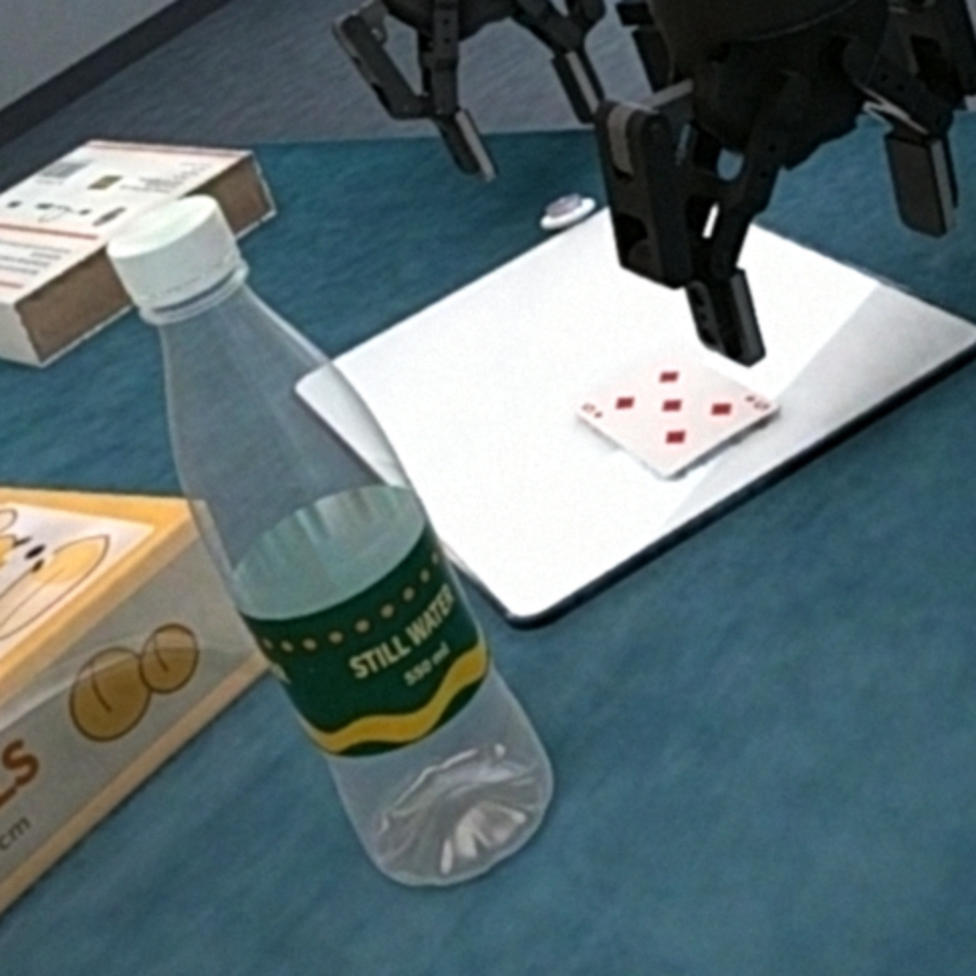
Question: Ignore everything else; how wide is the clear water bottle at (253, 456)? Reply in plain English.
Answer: To grasp the clear water bottle at (253, 456), the gripper must open about 6.0 centimeters.

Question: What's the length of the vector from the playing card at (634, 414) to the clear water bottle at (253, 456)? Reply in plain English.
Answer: The real-world distance between the playing card at (634, 414) and the clear water bottle at (253, 456) is approximately 27.9 centimeters.

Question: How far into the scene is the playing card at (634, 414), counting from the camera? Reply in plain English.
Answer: From where the picture was taken, the playing card at (634, 414) is about 74.1 centimeters away.

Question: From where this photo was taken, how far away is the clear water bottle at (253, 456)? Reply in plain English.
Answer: Relative to the camera, the clear water bottle at (253, 456) sits at a depth of 48.4 centimeters.

